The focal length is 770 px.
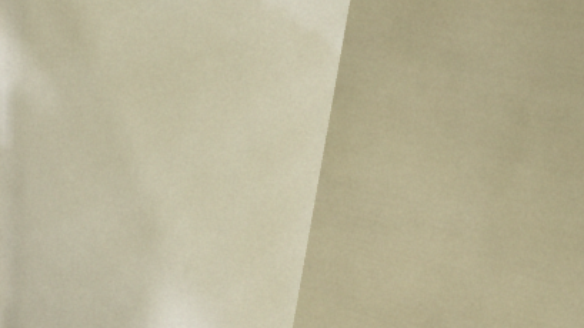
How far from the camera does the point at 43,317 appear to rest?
75 mm

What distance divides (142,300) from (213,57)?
1.23 inches

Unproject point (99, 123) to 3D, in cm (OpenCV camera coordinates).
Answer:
(-1.9, -0.4, 7.4)

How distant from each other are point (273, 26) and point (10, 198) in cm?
5.4

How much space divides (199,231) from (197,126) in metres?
0.02

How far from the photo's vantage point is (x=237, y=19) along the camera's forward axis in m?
0.10

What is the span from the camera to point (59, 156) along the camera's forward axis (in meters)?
0.07

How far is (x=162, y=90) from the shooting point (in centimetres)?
8.4

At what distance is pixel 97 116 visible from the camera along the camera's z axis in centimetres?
7.4

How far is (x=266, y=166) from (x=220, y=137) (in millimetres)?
21

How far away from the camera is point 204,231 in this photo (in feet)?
0.35

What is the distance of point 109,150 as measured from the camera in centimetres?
7.7

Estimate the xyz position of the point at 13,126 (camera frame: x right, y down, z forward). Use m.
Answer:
(-0.023, -0.003, 0.063)

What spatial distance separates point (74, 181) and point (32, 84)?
1.3 centimetres

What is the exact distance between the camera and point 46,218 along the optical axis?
7.1 cm

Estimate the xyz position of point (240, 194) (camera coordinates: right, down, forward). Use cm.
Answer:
(-0.8, 0.5, 11.5)

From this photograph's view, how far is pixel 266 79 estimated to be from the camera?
112 mm
